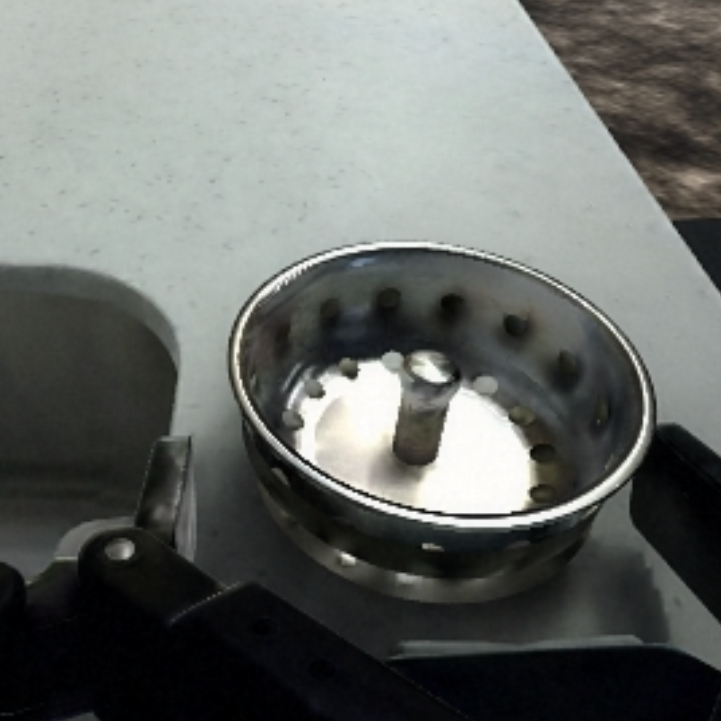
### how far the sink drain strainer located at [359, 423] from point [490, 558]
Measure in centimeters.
5.0 centimetres

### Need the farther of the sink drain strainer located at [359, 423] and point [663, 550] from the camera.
the sink drain strainer located at [359, 423]

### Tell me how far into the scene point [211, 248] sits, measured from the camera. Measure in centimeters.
23.7 centimetres

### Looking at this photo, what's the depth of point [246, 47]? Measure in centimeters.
36.0 centimetres

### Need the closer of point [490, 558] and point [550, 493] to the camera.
point [490, 558]

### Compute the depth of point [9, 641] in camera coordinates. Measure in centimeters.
9.7 centimetres

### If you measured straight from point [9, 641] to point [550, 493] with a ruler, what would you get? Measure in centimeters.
11.6 centimetres

